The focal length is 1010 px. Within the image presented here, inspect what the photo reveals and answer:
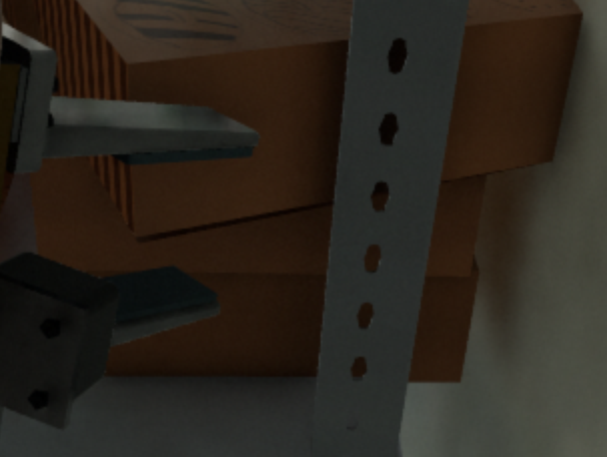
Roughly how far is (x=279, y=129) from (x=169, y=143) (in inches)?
3.36

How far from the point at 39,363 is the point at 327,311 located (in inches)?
6.89

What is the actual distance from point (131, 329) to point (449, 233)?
7.40 inches

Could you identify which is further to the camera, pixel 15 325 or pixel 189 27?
pixel 189 27

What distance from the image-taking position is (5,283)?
0.655ft

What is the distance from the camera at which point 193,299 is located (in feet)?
0.96

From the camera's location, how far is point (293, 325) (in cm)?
45.4

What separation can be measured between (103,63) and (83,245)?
0.12m

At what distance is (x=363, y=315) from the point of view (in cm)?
45.3

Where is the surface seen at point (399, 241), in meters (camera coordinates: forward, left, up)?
(0.351, -0.034, -0.005)

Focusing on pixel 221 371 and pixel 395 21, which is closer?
pixel 395 21

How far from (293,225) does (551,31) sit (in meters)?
0.13

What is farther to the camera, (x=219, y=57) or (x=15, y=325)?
(x=219, y=57)

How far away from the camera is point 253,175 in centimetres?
34.3

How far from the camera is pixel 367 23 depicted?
308mm

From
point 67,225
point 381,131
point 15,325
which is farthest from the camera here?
point 67,225

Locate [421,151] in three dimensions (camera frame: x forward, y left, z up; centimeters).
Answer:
(33.2, -3.9, 2.6)

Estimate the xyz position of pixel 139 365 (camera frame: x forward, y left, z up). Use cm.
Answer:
(46.2, 7.3, -6.2)

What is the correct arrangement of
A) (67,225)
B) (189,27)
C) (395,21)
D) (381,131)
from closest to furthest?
(395,21)
(189,27)
(381,131)
(67,225)

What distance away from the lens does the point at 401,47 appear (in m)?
0.34

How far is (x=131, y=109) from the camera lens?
265 millimetres

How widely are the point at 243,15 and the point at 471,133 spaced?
0.10 metres

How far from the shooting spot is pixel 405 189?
0.34m
